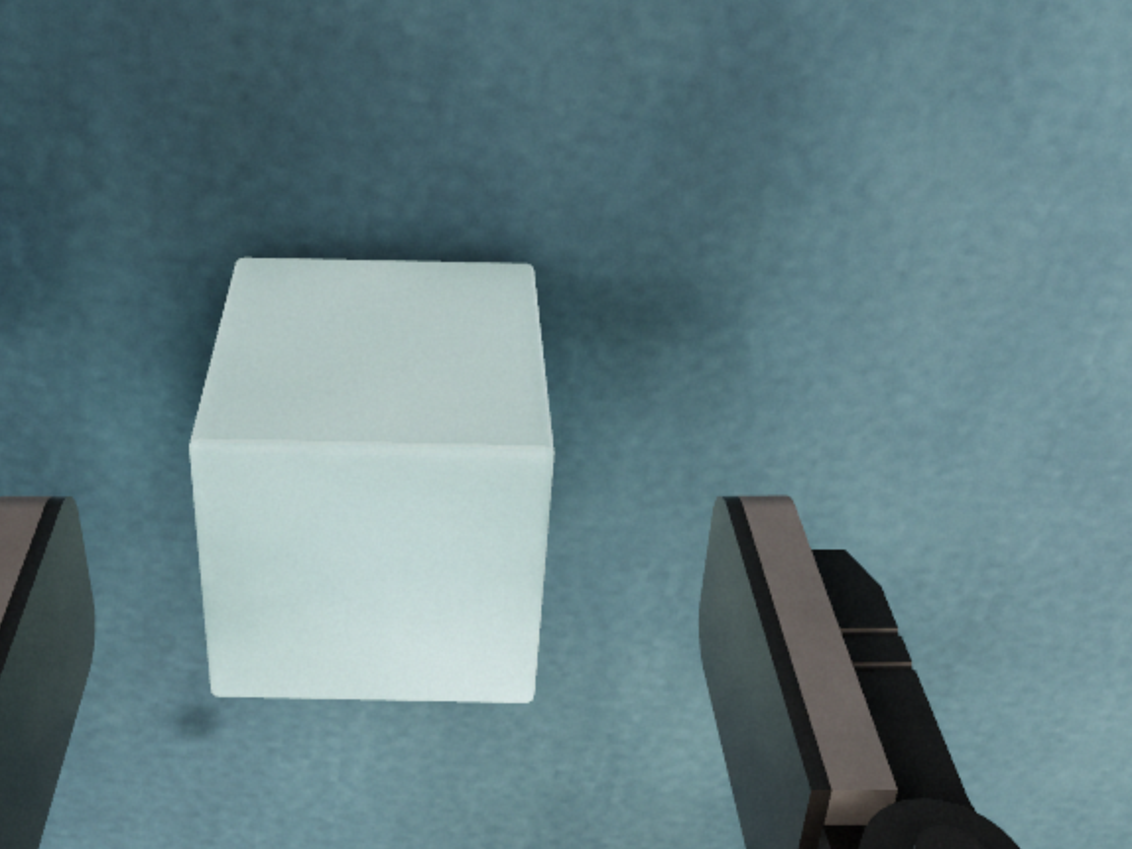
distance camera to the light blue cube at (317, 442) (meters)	0.134
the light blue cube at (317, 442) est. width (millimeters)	35
